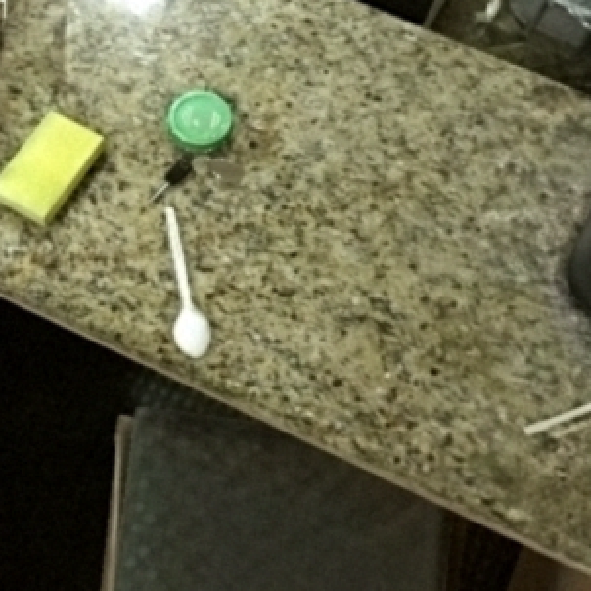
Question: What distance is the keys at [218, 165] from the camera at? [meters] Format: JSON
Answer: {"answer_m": 1.17}

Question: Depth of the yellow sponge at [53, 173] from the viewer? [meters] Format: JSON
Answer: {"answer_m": 1.13}

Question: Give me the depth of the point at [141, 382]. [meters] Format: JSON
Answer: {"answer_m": 2.09}

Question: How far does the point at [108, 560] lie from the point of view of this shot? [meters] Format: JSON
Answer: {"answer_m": 1.38}

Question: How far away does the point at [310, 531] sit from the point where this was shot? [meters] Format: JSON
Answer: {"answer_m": 1.35}

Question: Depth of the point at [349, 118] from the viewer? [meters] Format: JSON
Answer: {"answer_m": 1.22}

